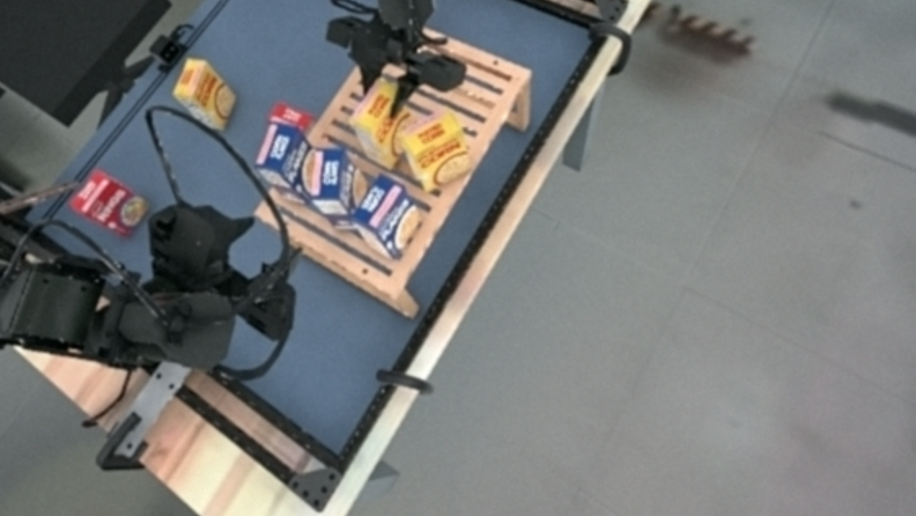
[request] I need the width of the red cereal box at x=108, y=194.
[a] 7.6 cm [b] 4.1 cm
[reply] a
[request] Can you tell how far the yellow cereal box at x=376, y=147 is from the camera?
[a] 86.5 cm [b] 46.4 cm [c] 161.4 cm
[reply] a
[request] Between the wooden slatted shelf at x=503, y=72 and the blue cereal box at x=389, y=209, what's closest to the camera?
[a] the wooden slatted shelf [b] the blue cereal box
[reply] b
